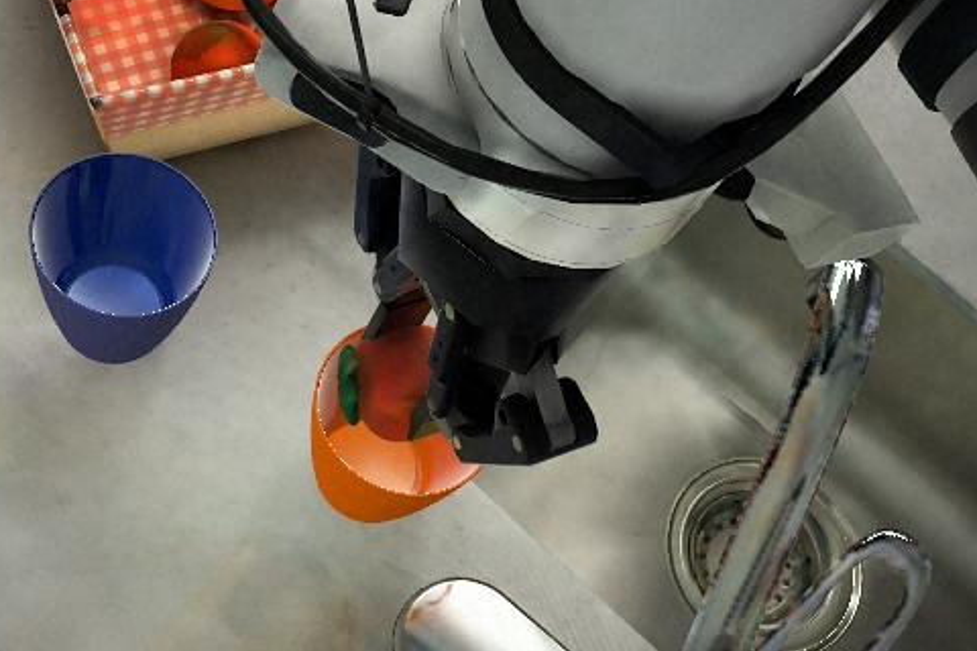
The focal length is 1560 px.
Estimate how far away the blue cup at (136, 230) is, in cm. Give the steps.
Real size ≈ 8.0 cm
Edges: (52, 315), (188, 179)
Apparent size = √((188 − 52)² + (315 − 179)²) = 192 px
Distance from the camera = focal length × real size / apparent size = 1560 × 8.0 / 192 = 65.0 cm
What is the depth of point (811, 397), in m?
0.602
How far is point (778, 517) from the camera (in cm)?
60.7
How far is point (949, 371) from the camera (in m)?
0.848
